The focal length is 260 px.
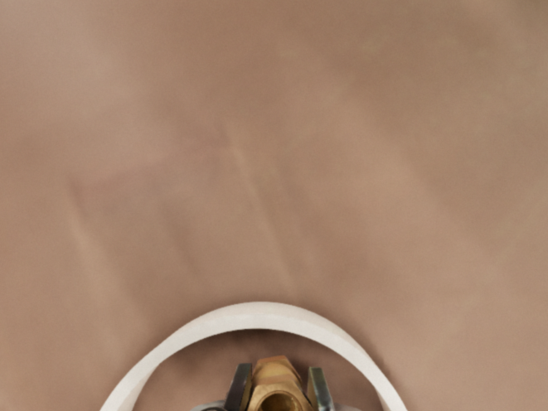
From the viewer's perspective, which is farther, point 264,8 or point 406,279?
point 264,8

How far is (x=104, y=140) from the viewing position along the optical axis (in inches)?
6.55

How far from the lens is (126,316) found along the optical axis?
0.150 metres

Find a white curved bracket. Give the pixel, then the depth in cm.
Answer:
(297, 318), 12.2 cm

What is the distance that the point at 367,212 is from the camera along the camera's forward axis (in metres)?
0.156

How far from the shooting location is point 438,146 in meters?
0.161

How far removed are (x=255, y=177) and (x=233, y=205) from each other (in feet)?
0.071

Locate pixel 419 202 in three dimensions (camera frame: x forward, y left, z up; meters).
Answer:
(0.156, -0.090, 0.001)

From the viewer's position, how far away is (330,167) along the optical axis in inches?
6.31

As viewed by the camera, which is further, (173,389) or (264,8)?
(264,8)

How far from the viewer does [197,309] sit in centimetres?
15.0

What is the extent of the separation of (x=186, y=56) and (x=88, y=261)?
140 millimetres

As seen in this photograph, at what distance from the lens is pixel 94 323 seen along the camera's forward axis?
0.493 feet

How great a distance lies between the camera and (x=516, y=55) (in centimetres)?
16.8

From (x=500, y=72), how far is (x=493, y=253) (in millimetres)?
118

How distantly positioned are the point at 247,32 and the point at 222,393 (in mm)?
220

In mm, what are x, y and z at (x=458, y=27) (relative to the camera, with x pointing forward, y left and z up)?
(172, -123, 118)
